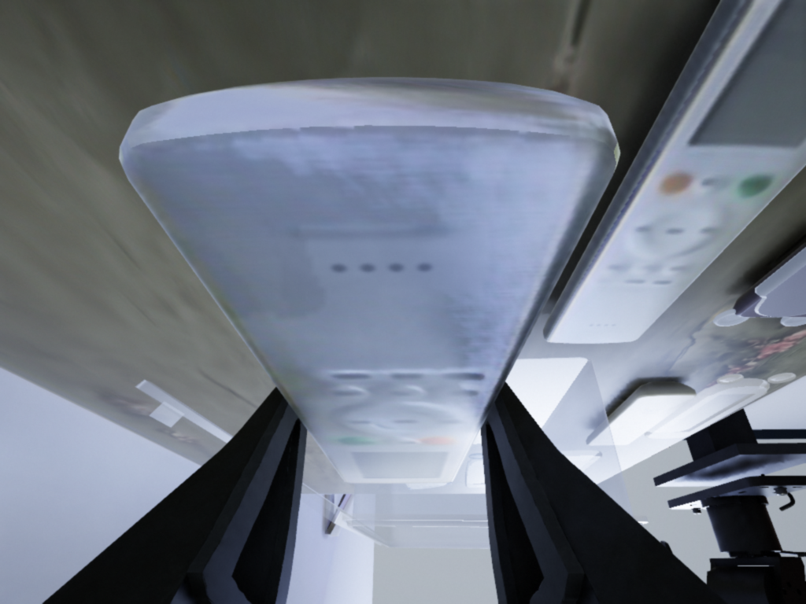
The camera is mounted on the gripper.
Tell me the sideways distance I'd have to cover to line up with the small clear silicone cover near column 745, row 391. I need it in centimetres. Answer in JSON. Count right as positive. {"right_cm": 26.6}
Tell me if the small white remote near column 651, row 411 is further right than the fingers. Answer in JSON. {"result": true}
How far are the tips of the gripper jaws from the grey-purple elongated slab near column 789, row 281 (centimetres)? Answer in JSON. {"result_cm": 19.0}
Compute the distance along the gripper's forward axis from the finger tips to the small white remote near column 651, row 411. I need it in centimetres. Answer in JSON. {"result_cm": 12.8}
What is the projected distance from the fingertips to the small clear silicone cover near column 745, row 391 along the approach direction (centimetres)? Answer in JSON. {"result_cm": 12.7}
